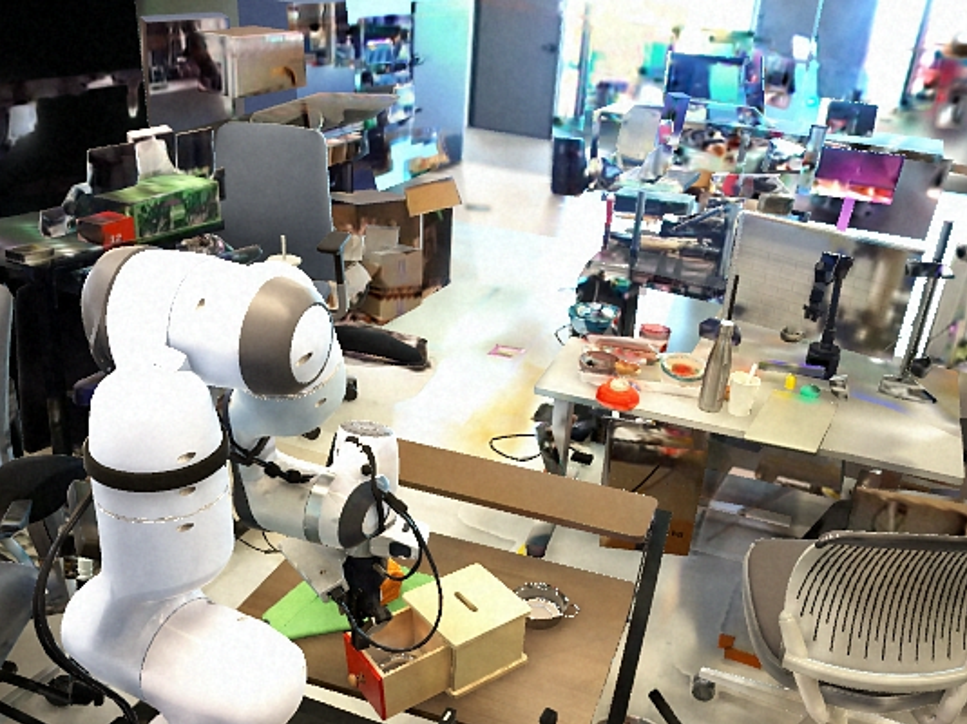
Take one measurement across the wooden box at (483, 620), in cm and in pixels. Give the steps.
Real size ≈ 18.8 cm
Edges: (478, 687), (487, 571)
Size in pixels = sqrt((487 - 478)^2 + (687 - 571)^2) = 116 px
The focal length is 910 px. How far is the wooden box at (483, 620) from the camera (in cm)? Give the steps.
Distance from the camera = focal length * real size / size in pixels = 910 * 18.8 / 116 = 147.5 cm
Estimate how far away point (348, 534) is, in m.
1.103
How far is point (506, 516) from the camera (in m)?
3.127
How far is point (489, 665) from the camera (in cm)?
143.4
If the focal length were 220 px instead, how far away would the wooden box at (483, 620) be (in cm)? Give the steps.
Distance from the camera = focal length * real size / size in pixels = 220 * 18.8 / 116 = 35.7 cm
